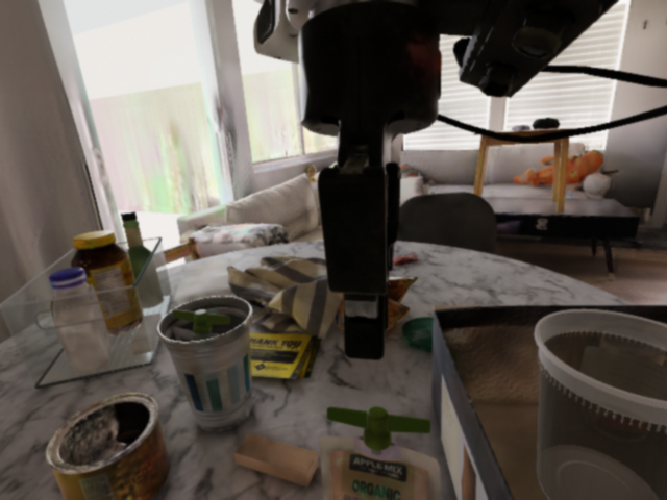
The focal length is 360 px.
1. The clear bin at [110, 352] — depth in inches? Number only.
18.8
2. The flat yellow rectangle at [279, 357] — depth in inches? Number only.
19.5
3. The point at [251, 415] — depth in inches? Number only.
15.8
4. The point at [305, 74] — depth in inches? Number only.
7.0
